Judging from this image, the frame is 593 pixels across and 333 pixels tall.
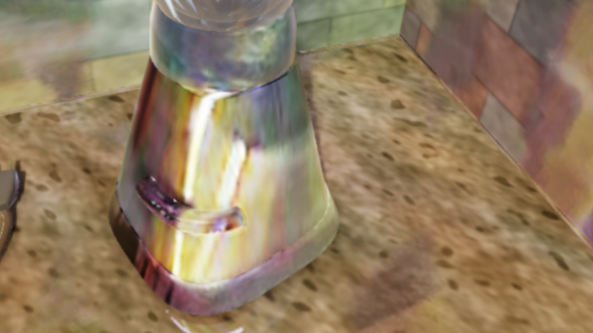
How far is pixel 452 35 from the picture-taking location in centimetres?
53.3

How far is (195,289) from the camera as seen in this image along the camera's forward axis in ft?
1.248

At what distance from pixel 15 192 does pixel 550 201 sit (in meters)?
0.365

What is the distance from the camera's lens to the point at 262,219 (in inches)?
14.92

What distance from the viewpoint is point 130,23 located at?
1.617 ft

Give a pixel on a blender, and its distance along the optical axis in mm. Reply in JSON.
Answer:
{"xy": [213, 124], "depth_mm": 334}

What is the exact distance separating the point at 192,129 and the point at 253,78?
0.041 m

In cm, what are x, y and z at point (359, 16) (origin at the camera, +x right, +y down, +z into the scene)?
(5.4, -13.0, 57.6)

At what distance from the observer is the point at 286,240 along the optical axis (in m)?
0.401

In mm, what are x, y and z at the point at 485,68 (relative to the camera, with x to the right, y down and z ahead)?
(143, -75, 503)

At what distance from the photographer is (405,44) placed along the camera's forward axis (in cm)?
60.3

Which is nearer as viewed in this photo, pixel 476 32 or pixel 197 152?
pixel 197 152

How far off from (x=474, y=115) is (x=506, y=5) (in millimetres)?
98

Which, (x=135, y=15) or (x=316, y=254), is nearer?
(x=316, y=254)

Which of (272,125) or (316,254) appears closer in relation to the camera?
(272,125)

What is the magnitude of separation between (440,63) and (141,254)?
30.1 cm

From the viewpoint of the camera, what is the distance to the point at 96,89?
520mm

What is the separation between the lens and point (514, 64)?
1.544 ft
